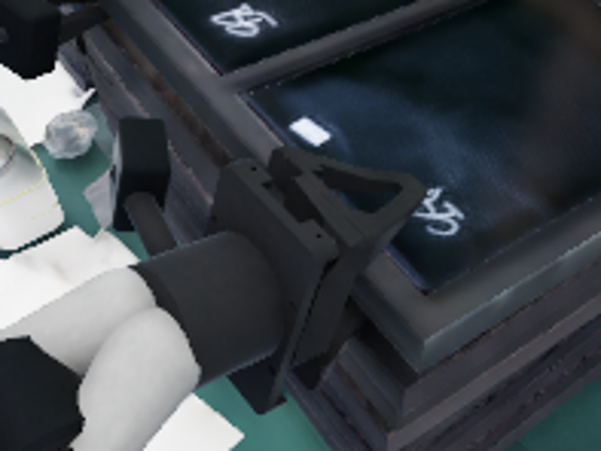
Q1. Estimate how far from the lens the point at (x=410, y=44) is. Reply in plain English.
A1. The depth of the point at (x=410, y=44) is 22 in.

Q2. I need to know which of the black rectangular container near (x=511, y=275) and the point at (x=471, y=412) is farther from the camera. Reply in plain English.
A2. Of the black rectangular container near (x=511, y=275) and the point at (x=471, y=412), the more remote from the camera is the point at (x=471, y=412).

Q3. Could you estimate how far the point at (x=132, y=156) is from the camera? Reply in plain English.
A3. By my estimate, the point at (x=132, y=156) is 17 in from the camera.

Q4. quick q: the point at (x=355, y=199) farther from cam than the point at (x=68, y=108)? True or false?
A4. false

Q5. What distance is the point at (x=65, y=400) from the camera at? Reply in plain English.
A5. The point at (x=65, y=400) lies at roughly 14 in from the camera.

